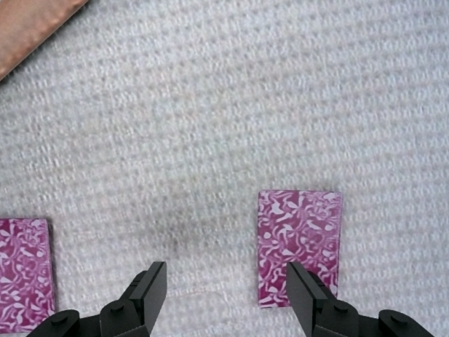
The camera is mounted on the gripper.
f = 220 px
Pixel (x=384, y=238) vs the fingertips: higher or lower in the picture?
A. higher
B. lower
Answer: A. higher
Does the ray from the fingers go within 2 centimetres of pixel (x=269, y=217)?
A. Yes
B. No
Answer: B. No
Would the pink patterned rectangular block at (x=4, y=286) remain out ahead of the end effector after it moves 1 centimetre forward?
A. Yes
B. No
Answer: A. Yes
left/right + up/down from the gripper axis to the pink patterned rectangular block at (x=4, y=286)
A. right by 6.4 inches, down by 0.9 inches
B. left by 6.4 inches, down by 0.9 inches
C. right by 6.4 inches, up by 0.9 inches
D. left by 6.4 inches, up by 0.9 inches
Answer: B. left by 6.4 inches, down by 0.9 inches
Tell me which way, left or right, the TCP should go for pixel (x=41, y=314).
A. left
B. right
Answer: A. left
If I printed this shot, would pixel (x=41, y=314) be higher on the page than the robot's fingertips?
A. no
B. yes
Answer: A. no
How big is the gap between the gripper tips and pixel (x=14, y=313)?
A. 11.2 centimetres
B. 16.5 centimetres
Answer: B. 16.5 centimetres
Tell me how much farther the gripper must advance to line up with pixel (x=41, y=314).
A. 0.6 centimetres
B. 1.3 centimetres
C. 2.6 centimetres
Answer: C. 2.6 centimetres
